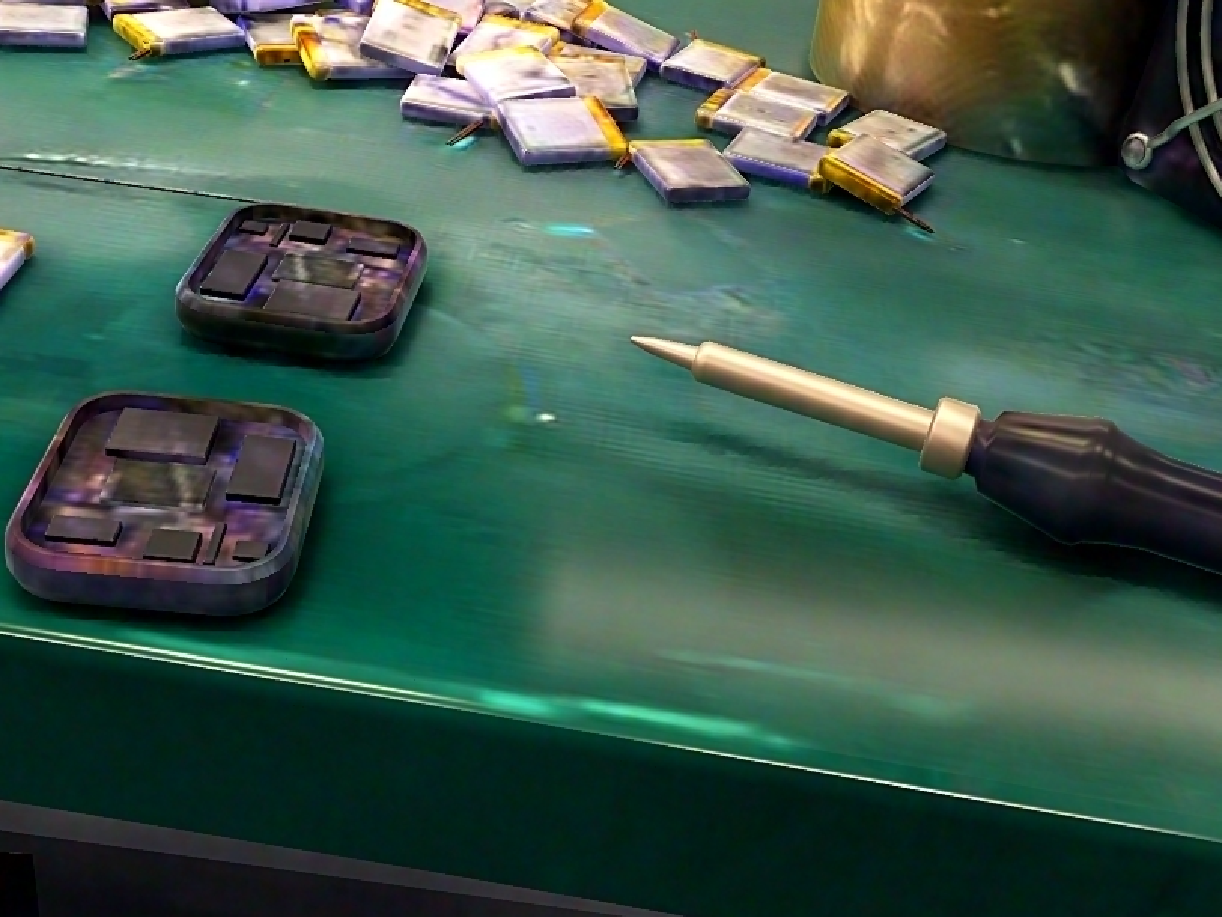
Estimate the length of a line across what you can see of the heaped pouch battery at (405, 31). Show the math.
Actual size ≈ 1.9 cm
Endpoints: (370, 20), (451, 47)
Size in the image = sqrt((451 - 370)^2 + (47 - 20)^2) = 85 px
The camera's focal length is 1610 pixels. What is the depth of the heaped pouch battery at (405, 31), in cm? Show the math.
Distance from the camera = focal length * actual size / size in the image = 1610 * 1.9 / 85 = 36.0 cm
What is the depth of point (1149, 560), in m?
0.250
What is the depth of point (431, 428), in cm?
25.6
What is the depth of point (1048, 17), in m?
0.368
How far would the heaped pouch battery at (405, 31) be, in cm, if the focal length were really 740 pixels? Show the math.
Distance from the camera = focal length * actual size / size in the image = 740 * 1.9 / 85 = 16.5 cm
